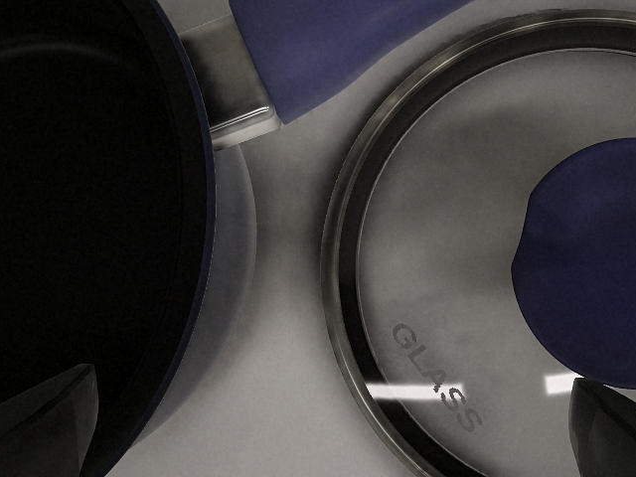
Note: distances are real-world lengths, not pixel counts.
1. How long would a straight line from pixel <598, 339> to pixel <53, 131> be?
194 mm.
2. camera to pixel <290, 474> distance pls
226 mm.
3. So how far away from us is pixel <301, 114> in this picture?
174 mm.
